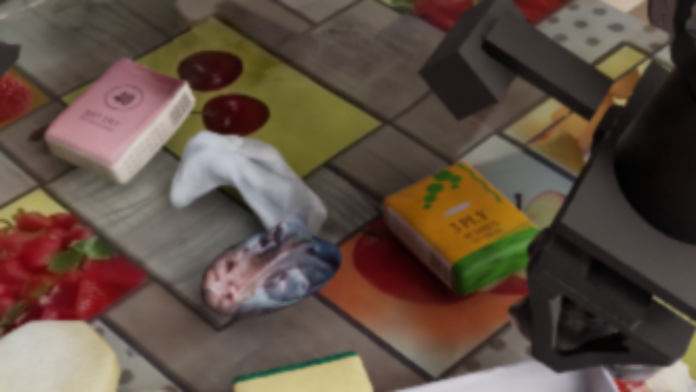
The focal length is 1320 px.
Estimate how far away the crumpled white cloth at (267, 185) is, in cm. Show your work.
True size ≈ 7.7 cm
Opposite edges: (179, 165), (318, 197)
Apparent size = sqrt((318 - 179)^2 + (197 - 165)^2) = 143 px
Depth = focal length * true size / apparent size = 1320 * 7.7 / 143 = 71.1 cm
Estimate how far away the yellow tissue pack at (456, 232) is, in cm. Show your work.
True size ≈ 5.6 cm
Opposite edges: (426, 263), (497, 191)
Apparent size = sqrt((497 - 426)^2 + (263 - 191)^2) = 101 px
Depth = focal length * true size / apparent size = 1320 * 5.6 / 101 = 73.2 cm
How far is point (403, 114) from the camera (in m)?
0.79
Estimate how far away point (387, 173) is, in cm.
75.4
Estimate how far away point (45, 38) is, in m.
0.84
